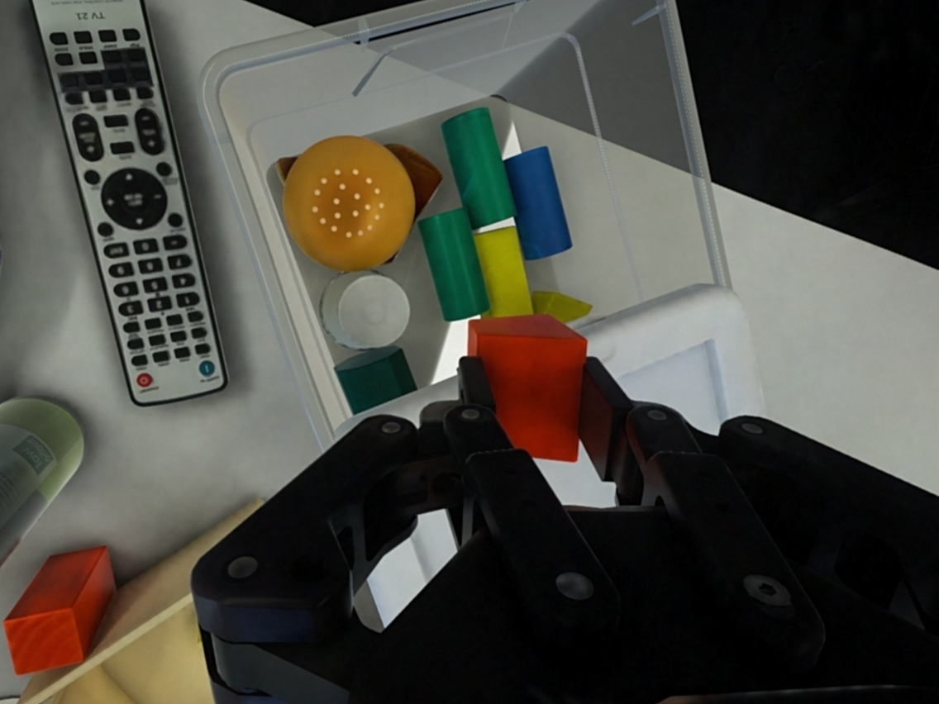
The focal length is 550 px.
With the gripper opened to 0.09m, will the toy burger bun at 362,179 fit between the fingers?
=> yep
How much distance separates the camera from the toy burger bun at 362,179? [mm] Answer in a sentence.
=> Along the camera's viewing axis, the toy burger bun at 362,179 is 284mm out.
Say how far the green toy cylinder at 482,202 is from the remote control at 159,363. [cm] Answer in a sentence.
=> A string stretched from the green toy cylinder at 482,202 to the remote control at 159,363 would measure 19.5cm.
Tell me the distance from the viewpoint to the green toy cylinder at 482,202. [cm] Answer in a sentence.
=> From the lens, the green toy cylinder at 482,202 is about 30.8cm away.
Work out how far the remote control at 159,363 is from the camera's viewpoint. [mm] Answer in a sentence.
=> From where the picture was taken, the remote control at 159,363 is about 285mm away.
